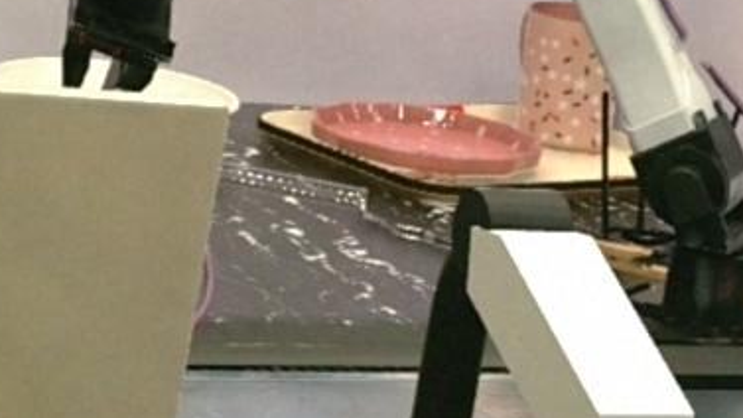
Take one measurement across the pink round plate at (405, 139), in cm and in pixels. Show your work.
Physical size ≈ 19.5 cm
Edges: (311, 125), (541, 155)
Size in the image = √((541 - 311)² + (155 - 125)²) = 232 px
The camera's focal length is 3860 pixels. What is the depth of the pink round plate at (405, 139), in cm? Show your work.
Depth = focal length × physical size / size in the image = 3860 × 19.5 / 232 = 324.4 cm
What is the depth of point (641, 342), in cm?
161.9
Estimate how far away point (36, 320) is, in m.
1.92
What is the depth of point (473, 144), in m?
3.31
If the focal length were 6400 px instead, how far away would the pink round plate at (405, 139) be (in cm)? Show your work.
Depth = focal length × physical size / size in the image = 6400 × 19.5 / 232 = 537.9 cm
